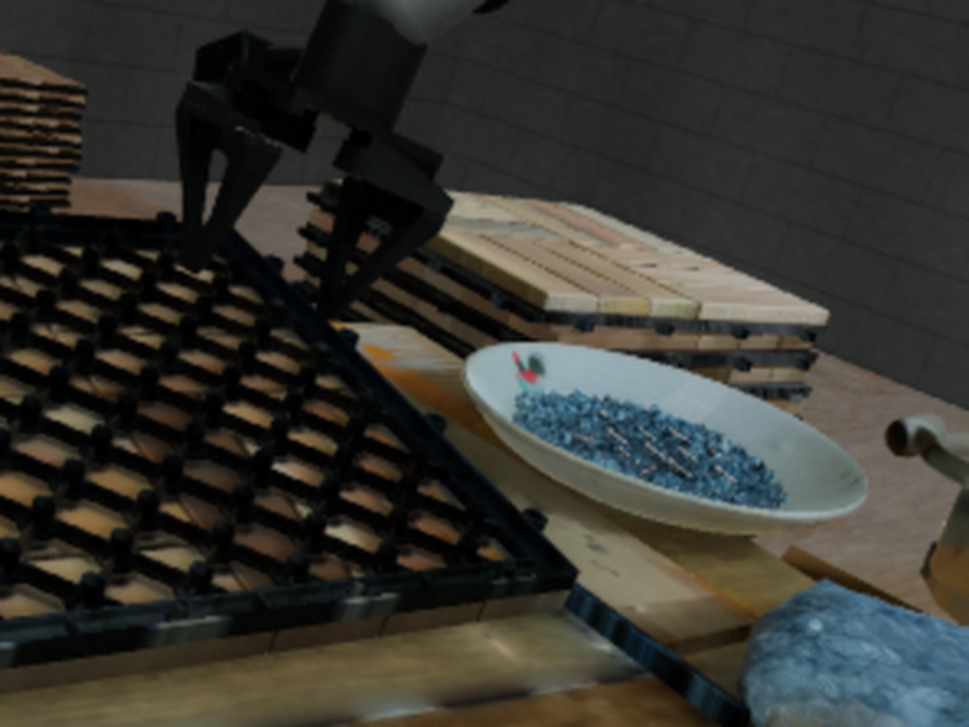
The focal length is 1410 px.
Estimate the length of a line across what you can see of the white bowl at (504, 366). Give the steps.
True span ≈ 21.4 cm
Opposite edges: (460, 377), (857, 509)
Span in pixels = √((857 - 460)² + (509 - 377)²) = 418 px
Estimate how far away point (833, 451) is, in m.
0.795
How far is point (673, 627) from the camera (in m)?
0.601
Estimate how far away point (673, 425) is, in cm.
82.7
